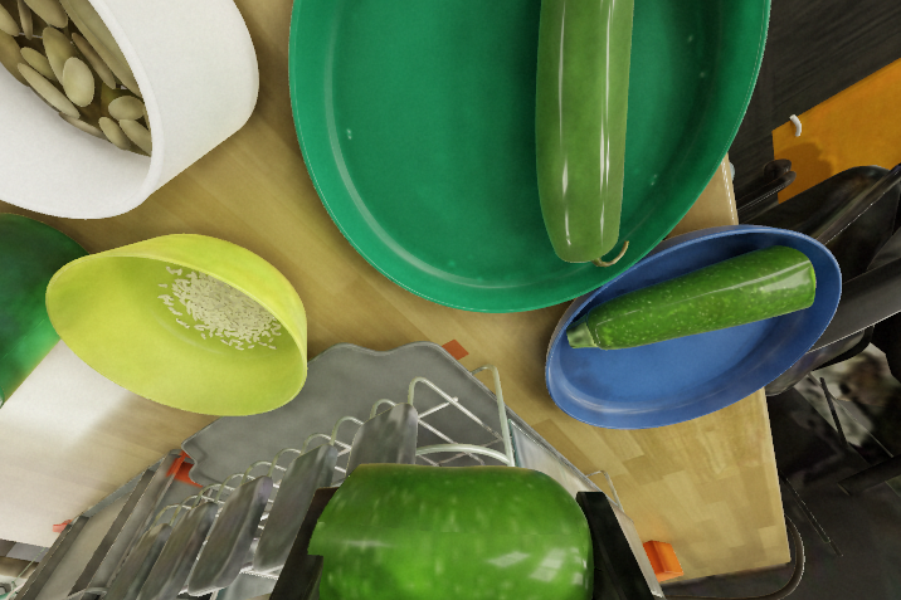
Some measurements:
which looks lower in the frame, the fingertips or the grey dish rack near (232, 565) the grey dish rack near (232, 565)
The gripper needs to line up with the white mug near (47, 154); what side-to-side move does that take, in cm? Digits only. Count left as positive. 13.4
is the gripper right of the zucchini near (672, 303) no
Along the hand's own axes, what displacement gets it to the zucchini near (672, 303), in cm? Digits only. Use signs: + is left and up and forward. (-12.3, 1.7, 11.6)
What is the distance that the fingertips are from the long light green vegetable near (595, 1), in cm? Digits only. 15.8
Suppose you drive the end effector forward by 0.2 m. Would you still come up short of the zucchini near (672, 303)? no
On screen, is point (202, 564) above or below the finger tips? below
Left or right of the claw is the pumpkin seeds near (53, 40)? left
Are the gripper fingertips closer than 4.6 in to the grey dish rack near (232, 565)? no
